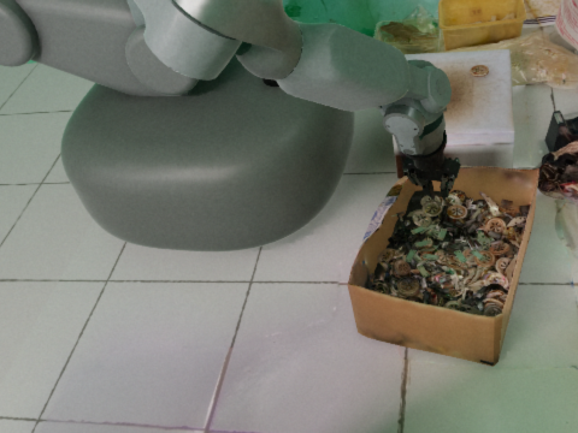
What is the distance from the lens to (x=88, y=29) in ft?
3.983

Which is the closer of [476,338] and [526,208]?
[476,338]

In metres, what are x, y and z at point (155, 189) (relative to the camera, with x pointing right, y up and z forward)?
(-0.233, 0.048, 1.163)

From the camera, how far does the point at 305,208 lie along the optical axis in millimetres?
1216

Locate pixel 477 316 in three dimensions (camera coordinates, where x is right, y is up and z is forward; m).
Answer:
(0.274, -0.146, 0.944)

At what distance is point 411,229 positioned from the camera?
122.2cm

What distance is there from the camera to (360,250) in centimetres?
108.9

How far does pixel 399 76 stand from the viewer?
820 millimetres

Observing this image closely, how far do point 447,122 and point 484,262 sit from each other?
12.45 inches

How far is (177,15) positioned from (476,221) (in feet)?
2.444

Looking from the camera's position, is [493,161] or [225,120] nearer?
[225,120]

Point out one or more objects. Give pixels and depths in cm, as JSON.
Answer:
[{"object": "cardboard box", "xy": [414, 331], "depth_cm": 103.5}]

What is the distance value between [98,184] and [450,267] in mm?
651

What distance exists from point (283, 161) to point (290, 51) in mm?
438

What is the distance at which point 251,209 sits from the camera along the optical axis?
1163 millimetres

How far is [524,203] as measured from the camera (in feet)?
3.979

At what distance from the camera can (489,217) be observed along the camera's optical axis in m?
1.223

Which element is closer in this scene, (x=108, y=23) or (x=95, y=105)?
(x=108, y=23)
